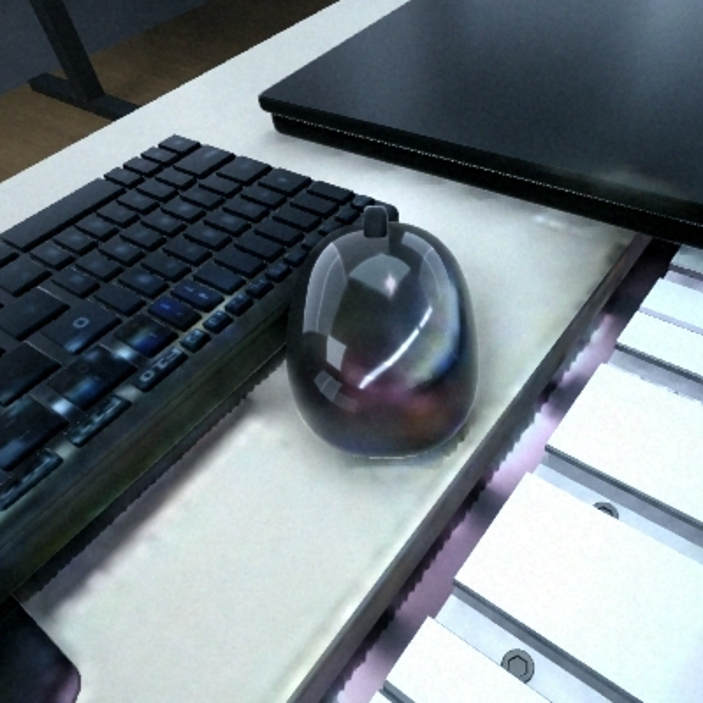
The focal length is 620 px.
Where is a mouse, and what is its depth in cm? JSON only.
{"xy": [413, 336], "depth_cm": 13.8}
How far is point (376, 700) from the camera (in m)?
0.115
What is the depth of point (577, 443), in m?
0.150
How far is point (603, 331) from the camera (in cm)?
20.1
